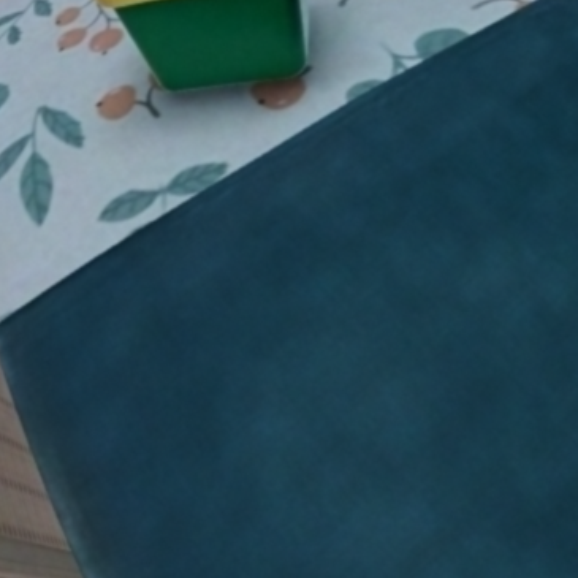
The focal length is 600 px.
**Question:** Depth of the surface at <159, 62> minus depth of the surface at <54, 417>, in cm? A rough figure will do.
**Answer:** 5 centimeters

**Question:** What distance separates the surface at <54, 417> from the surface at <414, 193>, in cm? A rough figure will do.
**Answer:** 16 centimeters

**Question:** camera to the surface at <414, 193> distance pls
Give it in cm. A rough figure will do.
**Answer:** 23 centimeters

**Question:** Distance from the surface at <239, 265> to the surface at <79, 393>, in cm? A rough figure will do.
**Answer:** 8 centimeters

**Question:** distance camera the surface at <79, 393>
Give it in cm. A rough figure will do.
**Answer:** 21 centimeters

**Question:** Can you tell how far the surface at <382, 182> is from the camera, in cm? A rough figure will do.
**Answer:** 23 centimeters

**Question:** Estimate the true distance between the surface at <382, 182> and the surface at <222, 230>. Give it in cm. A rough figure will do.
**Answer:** 7 centimeters

